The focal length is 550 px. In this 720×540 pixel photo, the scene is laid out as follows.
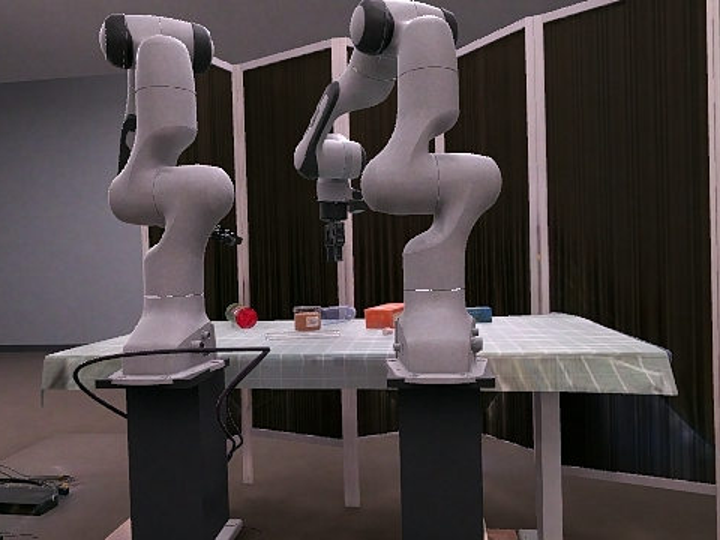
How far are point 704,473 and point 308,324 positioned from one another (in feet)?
4.158

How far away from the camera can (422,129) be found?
95.7 centimetres

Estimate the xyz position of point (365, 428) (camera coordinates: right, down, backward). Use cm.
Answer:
(1.8, 60.0, -208.3)

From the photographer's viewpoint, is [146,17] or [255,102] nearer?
[146,17]

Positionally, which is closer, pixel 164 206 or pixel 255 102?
pixel 164 206

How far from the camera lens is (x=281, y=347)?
4.338ft

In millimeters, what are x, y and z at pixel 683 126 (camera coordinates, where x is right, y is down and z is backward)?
(971, -431, -1686)

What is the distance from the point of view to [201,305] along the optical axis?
1.054 m

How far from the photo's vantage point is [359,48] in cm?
106.5

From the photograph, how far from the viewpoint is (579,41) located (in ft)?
6.087

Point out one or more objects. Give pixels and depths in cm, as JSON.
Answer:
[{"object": "clear rod", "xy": [278, 336], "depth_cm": 143.1}, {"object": "flat black box", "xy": [24, 497], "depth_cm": 208.2}]

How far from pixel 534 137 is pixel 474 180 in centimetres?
110.0

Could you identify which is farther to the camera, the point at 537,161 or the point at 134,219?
the point at 537,161

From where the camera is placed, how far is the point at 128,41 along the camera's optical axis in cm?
104.0

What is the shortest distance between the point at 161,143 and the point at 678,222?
150.7 cm

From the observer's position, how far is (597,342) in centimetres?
127.0

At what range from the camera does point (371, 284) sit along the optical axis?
83.24 inches

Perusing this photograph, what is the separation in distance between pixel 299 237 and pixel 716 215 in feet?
4.527
